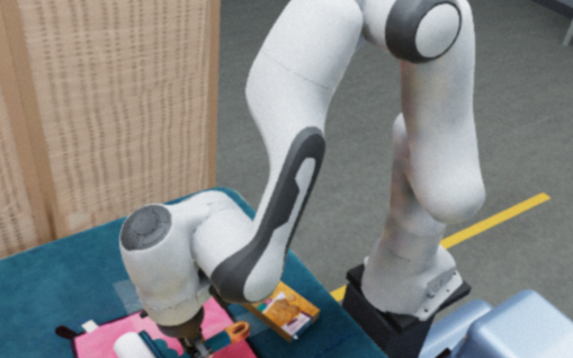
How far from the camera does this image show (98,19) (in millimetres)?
1169

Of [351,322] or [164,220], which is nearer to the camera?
[164,220]

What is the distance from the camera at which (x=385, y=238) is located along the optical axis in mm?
1117

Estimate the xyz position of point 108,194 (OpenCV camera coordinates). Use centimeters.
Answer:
(-41.8, 3.6, 142.0)

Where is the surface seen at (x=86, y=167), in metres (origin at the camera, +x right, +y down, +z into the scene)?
(-0.438, -0.026, 1.326)

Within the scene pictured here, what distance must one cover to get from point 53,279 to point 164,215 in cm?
53.2

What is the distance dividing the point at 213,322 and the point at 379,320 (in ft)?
1.080

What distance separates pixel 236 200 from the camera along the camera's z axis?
1419 mm

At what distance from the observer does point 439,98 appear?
0.873 m

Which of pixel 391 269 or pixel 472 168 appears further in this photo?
pixel 391 269

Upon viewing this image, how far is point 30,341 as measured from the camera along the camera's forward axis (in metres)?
1.073

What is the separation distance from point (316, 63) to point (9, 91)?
0.655 metres

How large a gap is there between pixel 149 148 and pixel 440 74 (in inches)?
32.27

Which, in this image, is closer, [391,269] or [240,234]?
[240,234]

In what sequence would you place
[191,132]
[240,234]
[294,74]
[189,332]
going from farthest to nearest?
[191,132] > [189,332] > [240,234] > [294,74]

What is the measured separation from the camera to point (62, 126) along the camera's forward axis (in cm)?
122.5

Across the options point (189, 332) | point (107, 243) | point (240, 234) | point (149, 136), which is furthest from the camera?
point (149, 136)

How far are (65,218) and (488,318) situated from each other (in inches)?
36.68

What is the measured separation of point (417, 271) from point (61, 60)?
0.782 metres

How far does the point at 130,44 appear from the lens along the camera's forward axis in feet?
4.121

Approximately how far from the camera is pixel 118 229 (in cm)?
131.1

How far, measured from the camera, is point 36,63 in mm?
1113

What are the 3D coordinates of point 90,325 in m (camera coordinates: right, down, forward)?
(-0.359, 0.270, 1.106)
